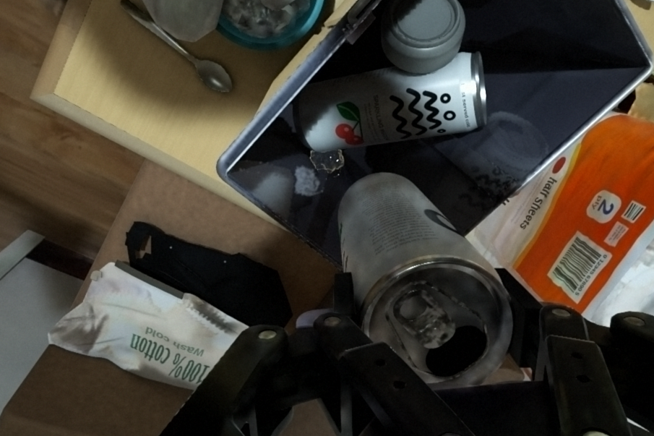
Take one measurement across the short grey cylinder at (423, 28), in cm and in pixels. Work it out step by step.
Real size ≈ 5.6 cm
Opposite edges: (380, 28), (464, 28)
Size in the image = 464 − 380 = 84 px
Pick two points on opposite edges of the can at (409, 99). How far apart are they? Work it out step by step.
Real size ≈ 14.8 cm
Opposite edges: (292, 116), (484, 89)
Size in the image = √((484 − 292)² + (116 − 89)²) = 194 px
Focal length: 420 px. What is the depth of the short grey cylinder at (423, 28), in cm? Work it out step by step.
Distance = focal length × real size ÷ size in the image = 420 × 5.6 ÷ 84 = 28.0 cm
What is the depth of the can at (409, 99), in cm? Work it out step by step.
Distance = focal length × real size ÷ size in the image = 420 × 14.8 ÷ 194 = 32.0 cm
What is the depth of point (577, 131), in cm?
25.3
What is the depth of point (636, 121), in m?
0.471
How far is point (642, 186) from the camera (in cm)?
40.9
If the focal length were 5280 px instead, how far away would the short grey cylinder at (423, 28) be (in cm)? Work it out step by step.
Distance = focal length × real size ÷ size in the image = 5280 × 5.6 ÷ 84 = 352.0 cm
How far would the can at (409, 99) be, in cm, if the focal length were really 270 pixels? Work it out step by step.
Distance = focal length × real size ÷ size in the image = 270 × 14.8 ÷ 194 = 20.6 cm
